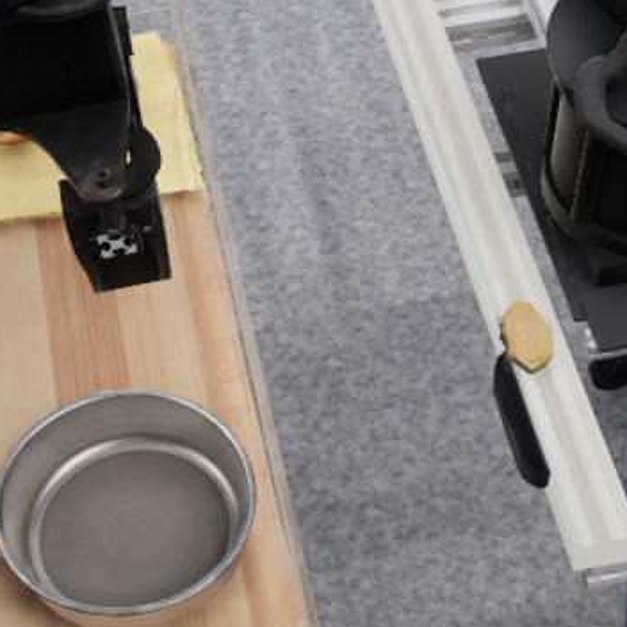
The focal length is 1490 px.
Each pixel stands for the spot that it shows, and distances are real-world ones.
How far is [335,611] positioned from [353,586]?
2.7cm

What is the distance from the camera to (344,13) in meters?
1.647

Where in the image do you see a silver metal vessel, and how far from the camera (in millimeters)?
[150, 480], 592 millimeters

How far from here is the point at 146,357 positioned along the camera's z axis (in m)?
0.631

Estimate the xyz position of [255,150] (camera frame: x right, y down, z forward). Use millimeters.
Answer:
(-59, -166, 1526)

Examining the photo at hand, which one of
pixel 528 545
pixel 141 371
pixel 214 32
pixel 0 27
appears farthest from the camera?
pixel 214 32

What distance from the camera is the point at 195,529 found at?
577mm

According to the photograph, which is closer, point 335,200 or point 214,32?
point 335,200

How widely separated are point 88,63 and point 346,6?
4.121 ft

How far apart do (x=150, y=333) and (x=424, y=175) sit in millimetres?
891

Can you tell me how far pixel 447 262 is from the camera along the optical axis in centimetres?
143.0

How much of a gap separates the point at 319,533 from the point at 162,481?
67.8 cm

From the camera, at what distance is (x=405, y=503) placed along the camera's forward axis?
127.1 centimetres

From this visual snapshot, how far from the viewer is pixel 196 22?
164.5 cm

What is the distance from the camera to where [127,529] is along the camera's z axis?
578mm

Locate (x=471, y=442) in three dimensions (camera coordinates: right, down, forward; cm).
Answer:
(13.8, 11.3, 130.6)

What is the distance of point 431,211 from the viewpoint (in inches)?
57.86

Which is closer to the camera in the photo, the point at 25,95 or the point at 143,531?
the point at 25,95
